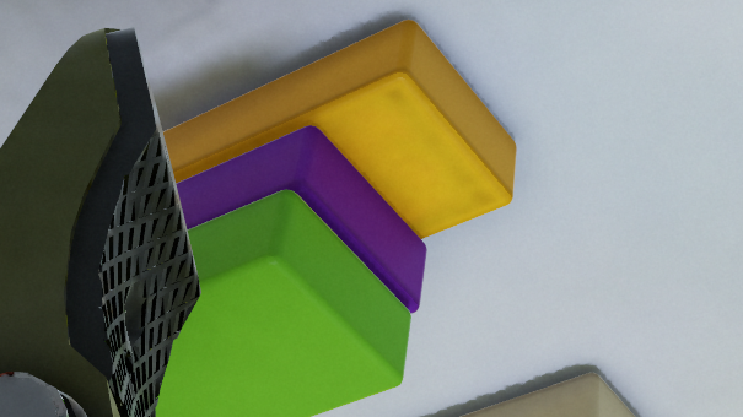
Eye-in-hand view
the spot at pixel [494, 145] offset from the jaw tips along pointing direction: 4.6cm
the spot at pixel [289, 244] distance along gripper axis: 1.8cm
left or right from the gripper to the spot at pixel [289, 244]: left
